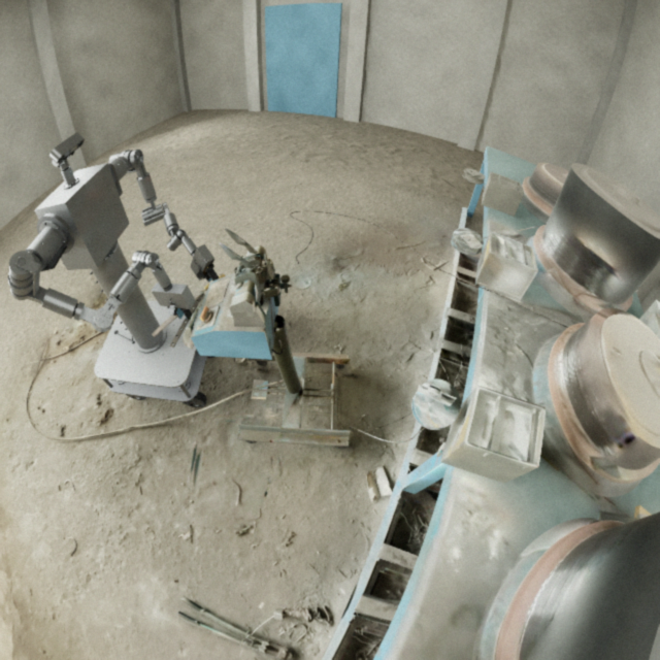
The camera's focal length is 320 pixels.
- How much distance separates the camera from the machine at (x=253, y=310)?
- 1.0 m
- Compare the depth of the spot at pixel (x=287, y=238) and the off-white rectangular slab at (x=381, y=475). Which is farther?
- the spot at pixel (x=287, y=238)
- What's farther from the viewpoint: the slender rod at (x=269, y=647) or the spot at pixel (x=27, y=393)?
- the spot at pixel (x=27, y=393)
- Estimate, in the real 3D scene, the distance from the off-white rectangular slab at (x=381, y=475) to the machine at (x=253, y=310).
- 1.1 m
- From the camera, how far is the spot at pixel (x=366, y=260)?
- 2.6 m
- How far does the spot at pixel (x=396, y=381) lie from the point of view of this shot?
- 1.9 m
